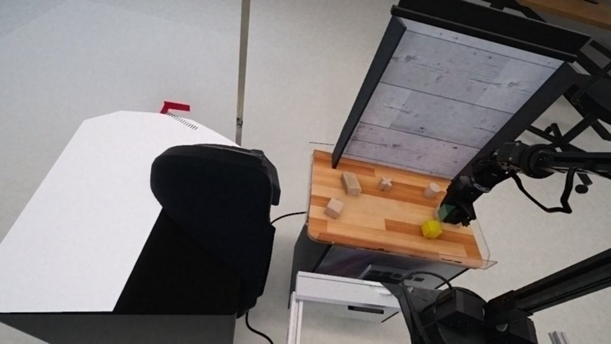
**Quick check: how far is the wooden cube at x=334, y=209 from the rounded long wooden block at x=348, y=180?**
9.8 cm

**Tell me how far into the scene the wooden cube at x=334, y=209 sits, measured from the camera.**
60.5 cm

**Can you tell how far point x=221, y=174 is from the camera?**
52.1 cm

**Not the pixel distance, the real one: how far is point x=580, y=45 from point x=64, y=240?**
98.4 cm

